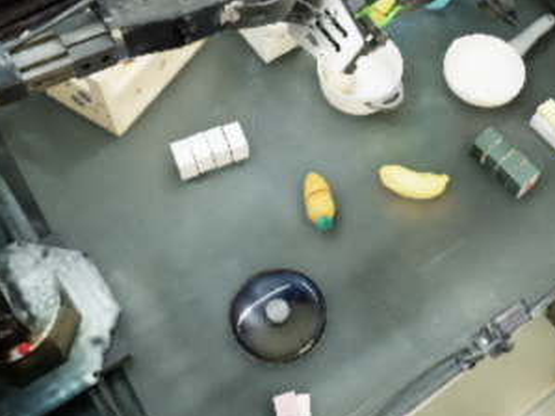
[request] Give me the width of the dark round lid located at column 268, row 320, please. Give it in cm. Reply in plain English.
[reply] Maybe 11.6 centimeters.
[request] If you measured straight from the yellow banana toy located at column 433, row 182 to the white toy frying pan located at column 502, row 67 with a ruler, what would you get? Give it in cm. Reply in plain English.
[reply] Just about 23.5 centimeters.
[request] For this image, determine the depth of the white toy frying pan located at column 502, row 67. Give it in cm. Reply in plain English.
[reply] That's 121.3 centimeters.
[request] Depth to the yellow banana toy located at column 433, row 182, please. Give it in cm. Reply in plain English.
[reply] Close to 107.9 centimeters.
